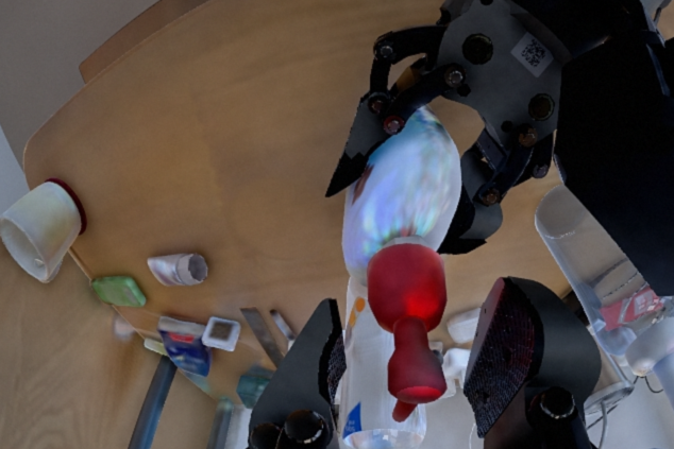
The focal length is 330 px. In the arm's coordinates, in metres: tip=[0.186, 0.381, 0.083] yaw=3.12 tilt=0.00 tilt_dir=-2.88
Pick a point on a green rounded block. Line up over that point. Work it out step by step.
Green rounded block: pixel (108, 290)
Going straight down, the gripper lands at: (406, 259)
Gap right in the picture ≈ -0.375 m
Gap up in the picture ≈ -0.193 m
Picture right, in the arm's axes = (cos(yaw), sin(yaw)) = (cos(3.12), sin(3.12)) = (-1.000, 0.022)
Picture up, in the arm's axes = (-sin(yaw), cos(yaw)) = (-0.022, -1.000)
Move = gap right × picture right + gap up × picture up = -0.375 × (-1.000, 0.022) + (-0.193) × (-0.022, -1.000) = (0.379, 0.185) m
New position = tip + move = (0.186, 0.381) + (0.379, 0.185) = (0.565, 0.566) m
Length of the move = √(0.379² + 0.185²) = 0.422 m
Lined up to begin with (within 0.02 m)? 0.422 ≥ 0.02, so no
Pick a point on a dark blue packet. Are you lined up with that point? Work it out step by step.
Dark blue packet: pixel (183, 348)
Going straight down, the gripper lands at: (406, 259)
Gap right in the picture ≈ -0.287 m
Gap up in the picture ≈ -0.294 m
Picture right, in the arm's axes = (cos(yaw), sin(yaw)) = (cos(3.12), sin(3.12)) = (-1.000, 0.022)
Picture up, in the arm's axes = (-sin(yaw), cos(yaw)) = (-0.022, -1.000)
Move = gap right × picture right + gap up × picture up = -0.287 × (-1.000, 0.022) + (-0.294) × (-0.022, -1.000) = (0.293, 0.288) m
New position = tip + move = (0.186, 0.381) + (0.293, 0.288) = (0.479, 0.669) m
Length of the move = √(0.293² + 0.288²) = 0.411 m
Lined up (within 0.02 m)? 0.411 ≥ 0.02, so no
